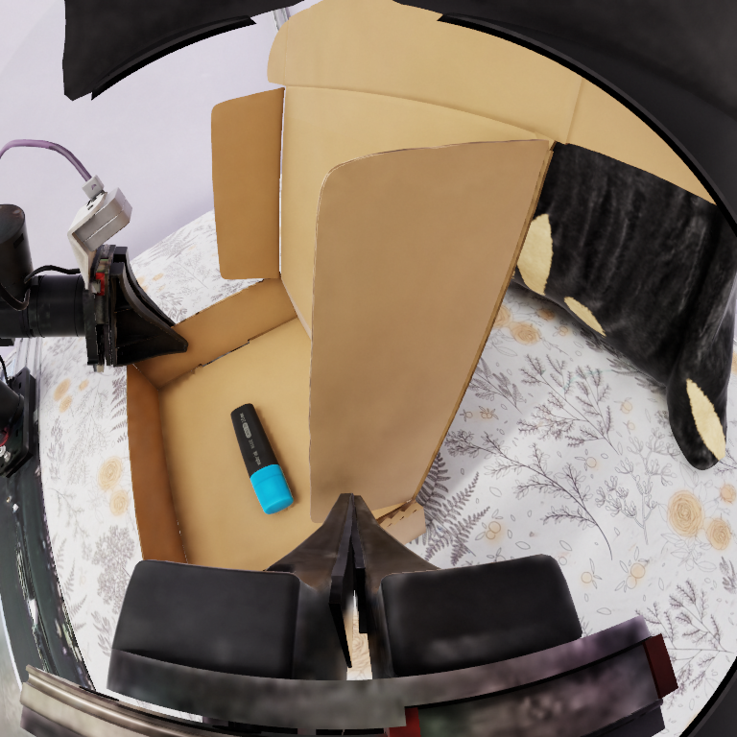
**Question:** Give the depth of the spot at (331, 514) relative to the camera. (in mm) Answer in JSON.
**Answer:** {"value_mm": 113}

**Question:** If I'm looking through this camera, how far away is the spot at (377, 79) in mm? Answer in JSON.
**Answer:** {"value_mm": 128}

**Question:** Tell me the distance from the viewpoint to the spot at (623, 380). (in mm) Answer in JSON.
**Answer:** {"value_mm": 284}

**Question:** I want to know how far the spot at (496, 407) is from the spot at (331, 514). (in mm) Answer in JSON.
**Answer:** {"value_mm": 216}

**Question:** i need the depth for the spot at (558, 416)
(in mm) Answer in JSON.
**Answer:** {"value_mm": 277}

